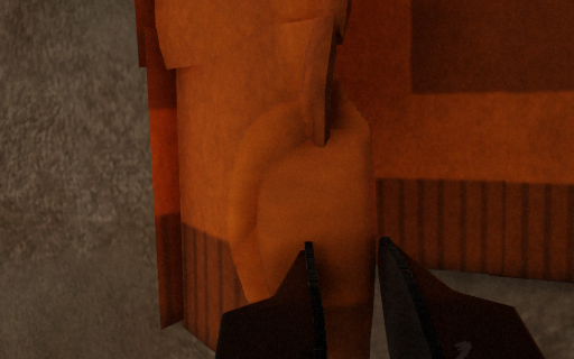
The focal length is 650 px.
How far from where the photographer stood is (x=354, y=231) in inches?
4.30

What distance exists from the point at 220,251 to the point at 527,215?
0.105 m

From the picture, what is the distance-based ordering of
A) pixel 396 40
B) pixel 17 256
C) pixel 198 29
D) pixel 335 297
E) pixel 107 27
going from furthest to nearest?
pixel 17 256, pixel 107 27, pixel 396 40, pixel 198 29, pixel 335 297

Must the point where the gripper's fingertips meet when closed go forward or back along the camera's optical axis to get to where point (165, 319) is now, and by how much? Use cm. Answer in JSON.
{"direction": "forward", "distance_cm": 6.0}

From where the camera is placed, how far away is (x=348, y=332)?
0.111 meters

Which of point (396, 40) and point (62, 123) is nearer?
point (396, 40)

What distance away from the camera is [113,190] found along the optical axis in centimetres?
28.8

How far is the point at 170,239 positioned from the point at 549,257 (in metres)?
0.120

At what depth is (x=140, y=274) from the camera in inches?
11.34

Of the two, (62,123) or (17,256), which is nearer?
(62,123)

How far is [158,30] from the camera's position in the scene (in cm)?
17.1

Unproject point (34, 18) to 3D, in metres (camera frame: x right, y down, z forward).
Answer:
(-0.115, -0.073, 0.295)

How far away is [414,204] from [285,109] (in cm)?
12.2

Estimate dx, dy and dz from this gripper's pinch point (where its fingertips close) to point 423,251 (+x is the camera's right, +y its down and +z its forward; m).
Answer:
(0.037, 0.013, 0.105)

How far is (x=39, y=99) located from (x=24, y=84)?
1.2 centimetres

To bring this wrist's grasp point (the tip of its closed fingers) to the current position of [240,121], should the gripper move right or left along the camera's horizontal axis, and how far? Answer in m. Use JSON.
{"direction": "left", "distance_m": 0.021}

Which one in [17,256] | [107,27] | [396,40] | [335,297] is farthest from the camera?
[17,256]

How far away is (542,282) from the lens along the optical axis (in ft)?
0.701

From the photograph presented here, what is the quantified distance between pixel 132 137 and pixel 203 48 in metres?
0.132

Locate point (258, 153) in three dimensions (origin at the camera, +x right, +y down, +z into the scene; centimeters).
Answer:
(-0.5, -0.4, 11.0)

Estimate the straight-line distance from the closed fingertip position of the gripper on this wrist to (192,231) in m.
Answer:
0.065

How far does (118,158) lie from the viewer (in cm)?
28.5

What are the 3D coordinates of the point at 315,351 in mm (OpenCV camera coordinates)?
(3, 19, 72)

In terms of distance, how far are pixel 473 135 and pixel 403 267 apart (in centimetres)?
12.8

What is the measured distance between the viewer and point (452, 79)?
213mm

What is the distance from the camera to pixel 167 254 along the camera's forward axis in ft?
0.585

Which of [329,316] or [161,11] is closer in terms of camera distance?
[329,316]
